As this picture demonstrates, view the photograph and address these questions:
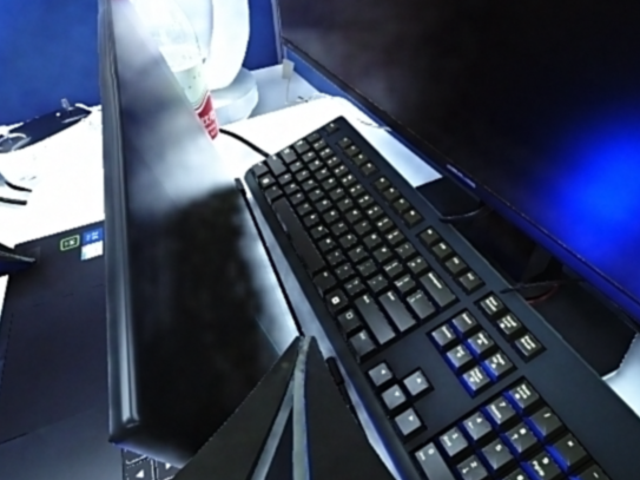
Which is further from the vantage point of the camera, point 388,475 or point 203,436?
point 203,436

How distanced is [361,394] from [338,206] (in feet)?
0.61

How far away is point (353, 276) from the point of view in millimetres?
369

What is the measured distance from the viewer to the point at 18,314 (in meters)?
0.37

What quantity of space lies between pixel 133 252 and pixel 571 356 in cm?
29.3

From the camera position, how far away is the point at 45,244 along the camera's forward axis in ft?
1.40

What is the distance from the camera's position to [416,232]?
0.38 meters

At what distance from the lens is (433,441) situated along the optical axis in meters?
0.27

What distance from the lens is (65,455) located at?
28.6 centimetres

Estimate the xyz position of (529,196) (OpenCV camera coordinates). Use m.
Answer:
(0.124, -0.026, 0.235)

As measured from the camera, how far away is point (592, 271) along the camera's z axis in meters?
0.21

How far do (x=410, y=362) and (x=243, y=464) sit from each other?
265 millimetres

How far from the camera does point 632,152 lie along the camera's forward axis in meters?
0.17

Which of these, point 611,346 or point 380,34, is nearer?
point 380,34

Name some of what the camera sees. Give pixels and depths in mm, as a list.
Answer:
- black keyboard (443, 407): 287 mm

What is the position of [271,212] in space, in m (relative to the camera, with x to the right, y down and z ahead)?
(-0.053, -0.030, 0.453)

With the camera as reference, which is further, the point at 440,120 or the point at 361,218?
the point at 361,218

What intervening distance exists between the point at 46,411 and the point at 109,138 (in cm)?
27.3
